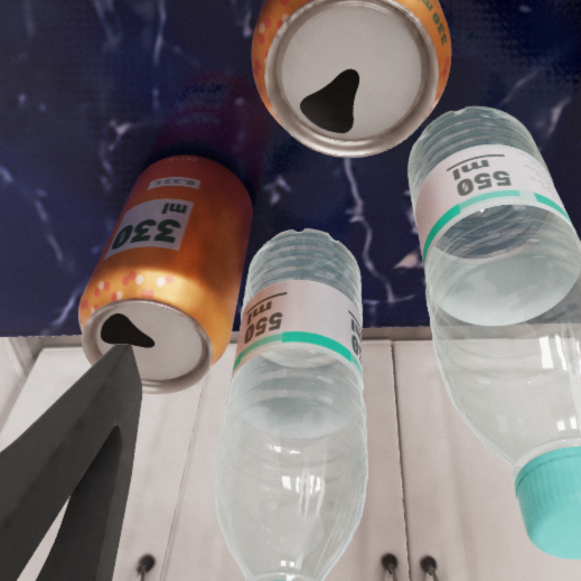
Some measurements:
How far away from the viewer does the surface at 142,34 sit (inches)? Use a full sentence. Relative to the camera, the surface at 142,34 sits at a depth of 12.7 in.
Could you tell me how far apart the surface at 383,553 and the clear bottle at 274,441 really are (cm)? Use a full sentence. The straight-line distance between the surface at 383,553 and the clear bottle at 274,441 is 95.3 cm.
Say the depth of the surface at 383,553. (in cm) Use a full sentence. Measured from the camera, the surface at 383,553 is 113.0 cm away.
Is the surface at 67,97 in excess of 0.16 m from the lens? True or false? True.
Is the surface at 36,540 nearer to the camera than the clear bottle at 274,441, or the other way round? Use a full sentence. Between the clear bottle at 274,441 and the surface at 36,540, the one more in the foreground is the surface at 36,540.
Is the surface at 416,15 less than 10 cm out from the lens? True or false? False.
